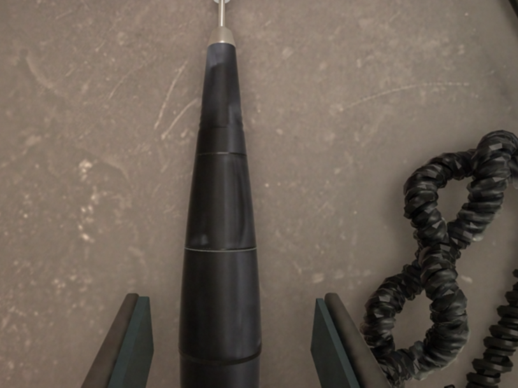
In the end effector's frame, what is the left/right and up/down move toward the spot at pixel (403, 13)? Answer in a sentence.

In the gripper's own frame, pointing the fingers straight at the spot at pixel (403, 13) calls for a shift of 7 centimeters right and 9 centimeters up.

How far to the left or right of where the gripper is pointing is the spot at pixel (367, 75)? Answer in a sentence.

With respect to the gripper tips, the lateral displacement of the spot at pixel (367, 75) is 5 centimeters right.

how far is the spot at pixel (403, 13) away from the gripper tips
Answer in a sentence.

Distance from the claw tips to the spot at pixel (403, 13) is estimated at 13 centimeters.

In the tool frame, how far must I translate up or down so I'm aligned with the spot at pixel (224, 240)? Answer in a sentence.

In gripper coordinates, the vertical correction needed to align with the spot at pixel (224, 240) is 2 centimeters up.

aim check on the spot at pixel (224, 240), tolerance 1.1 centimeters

no

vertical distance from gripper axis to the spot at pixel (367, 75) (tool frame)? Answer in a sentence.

The TCP, moving up or down in the tool frame to center on the spot at pixel (367, 75), needs to go 7 centimeters up.

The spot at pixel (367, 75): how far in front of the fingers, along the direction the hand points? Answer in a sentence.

In the pointing direction, the distance still to close between the jaws and the spot at pixel (367, 75) is 6 centimeters.

